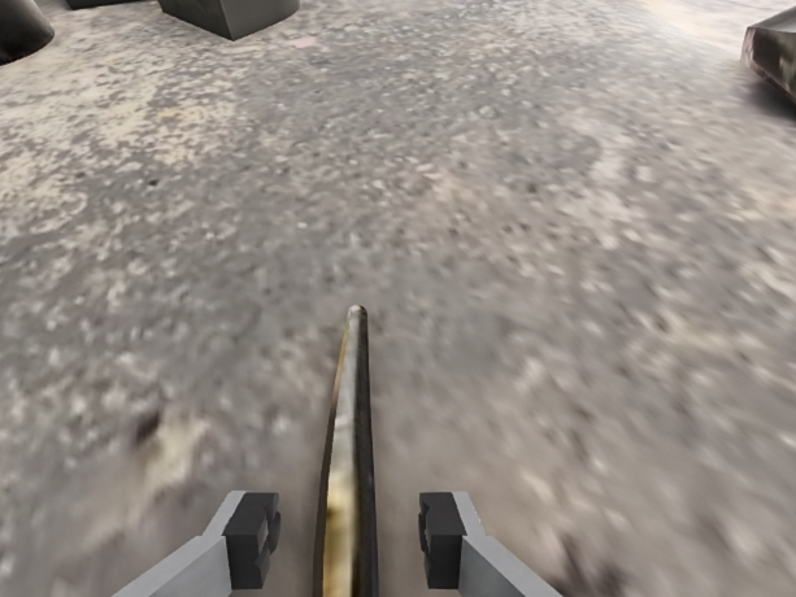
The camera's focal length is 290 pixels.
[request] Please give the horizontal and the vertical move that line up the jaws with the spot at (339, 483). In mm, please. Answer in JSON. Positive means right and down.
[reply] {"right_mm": -4, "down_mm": -1}
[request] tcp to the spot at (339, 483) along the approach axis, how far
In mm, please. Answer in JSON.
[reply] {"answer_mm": 9}
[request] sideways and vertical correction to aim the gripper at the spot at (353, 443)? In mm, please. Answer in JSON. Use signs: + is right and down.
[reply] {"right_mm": 0, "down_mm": -10}
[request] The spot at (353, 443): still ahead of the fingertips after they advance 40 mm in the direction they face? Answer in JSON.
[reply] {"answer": false}
